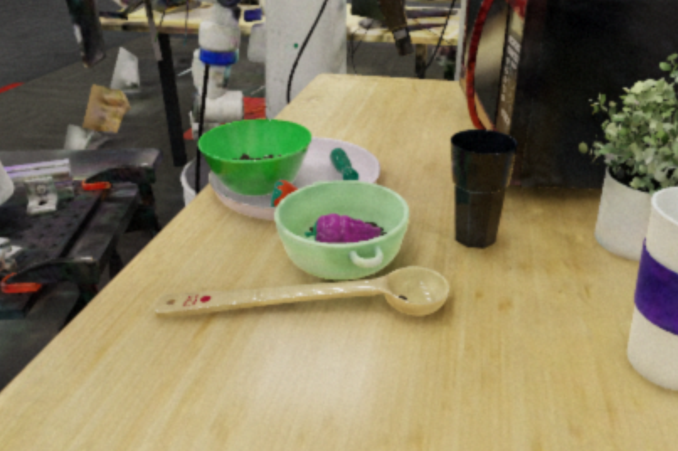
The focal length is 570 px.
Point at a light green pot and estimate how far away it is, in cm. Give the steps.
Position in the image: (288, 212)
Opposite edges: (277, 229), (407, 229)
Apparent span = 407 − 277 = 130 px
Actual span ≈ 14.2 cm
Distance = focal length × actual span / apparent span = 570 × 14.2 / 130 = 62.3 cm
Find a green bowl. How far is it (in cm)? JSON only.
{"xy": [263, 132], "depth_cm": 87.8}
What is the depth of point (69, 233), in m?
0.745
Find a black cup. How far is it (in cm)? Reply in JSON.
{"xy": [485, 155], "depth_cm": 62.5}
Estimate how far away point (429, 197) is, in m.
0.811
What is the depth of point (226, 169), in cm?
75.2
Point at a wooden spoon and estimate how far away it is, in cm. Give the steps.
Position in the image: (423, 293)
Opposite edges: (178, 293), (448, 289)
Apparent span = √((448 − 178)² + (293 − 289)²) = 270 px
Actual span ≈ 28.1 cm
Distance = focal length × actual span / apparent span = 570 × 28.1 / 270 = 59.3 cm
